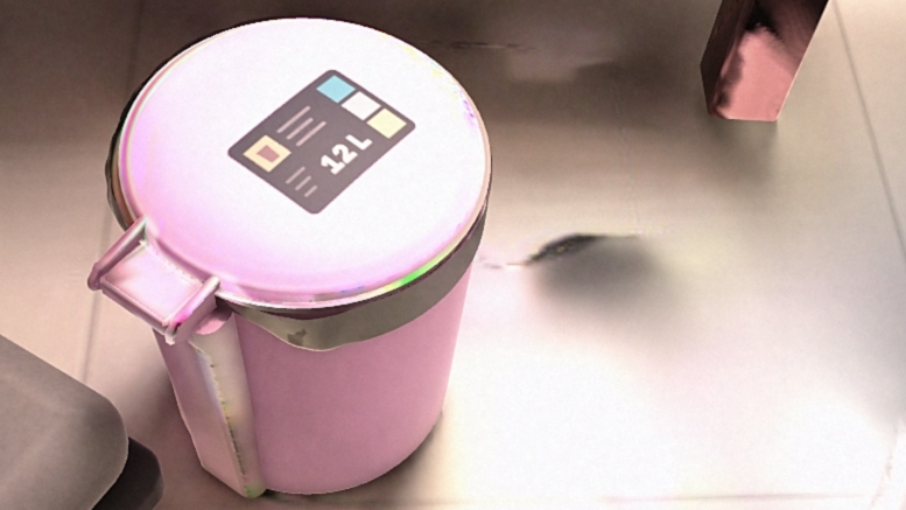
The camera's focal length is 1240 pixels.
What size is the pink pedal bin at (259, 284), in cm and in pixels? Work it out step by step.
Real size ≈ 38.1 cm
Edges: (228, 485), (335, 18)
Size in pixels = √((335 − 228)² + (485 − 18)²) = 479 px
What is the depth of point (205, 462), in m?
1.024
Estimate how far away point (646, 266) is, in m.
1.239
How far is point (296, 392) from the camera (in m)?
0.887
